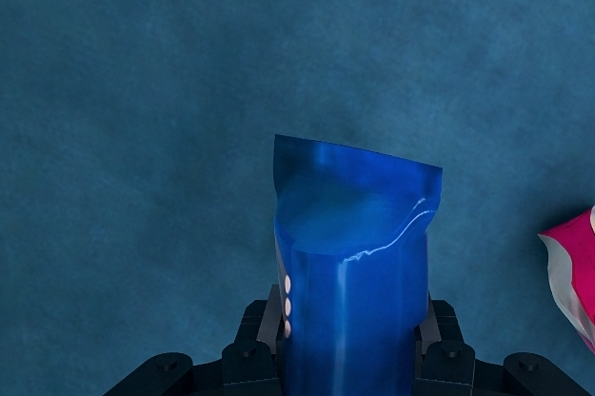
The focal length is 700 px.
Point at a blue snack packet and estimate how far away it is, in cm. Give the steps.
Position in the image: (324, 192)
Endpoints: (278, 272), (428, 272)
Apparent span = 428 - 278 = 150 px
True span ≈ 4.0 cm
Depth = focal length × true span / apparent span = 700 × 4.0 / 150 = 18.7 cm
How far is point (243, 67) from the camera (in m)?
0.289
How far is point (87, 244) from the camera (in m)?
0.314
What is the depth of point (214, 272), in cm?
32.0
